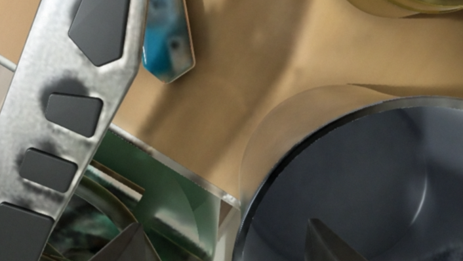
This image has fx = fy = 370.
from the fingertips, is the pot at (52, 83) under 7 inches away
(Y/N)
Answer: Y
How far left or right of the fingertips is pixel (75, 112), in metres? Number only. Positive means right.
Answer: -0.050
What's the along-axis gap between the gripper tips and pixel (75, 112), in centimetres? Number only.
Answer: 2.7
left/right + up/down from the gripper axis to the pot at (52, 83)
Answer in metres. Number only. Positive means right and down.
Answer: [-0.057, -0.037]
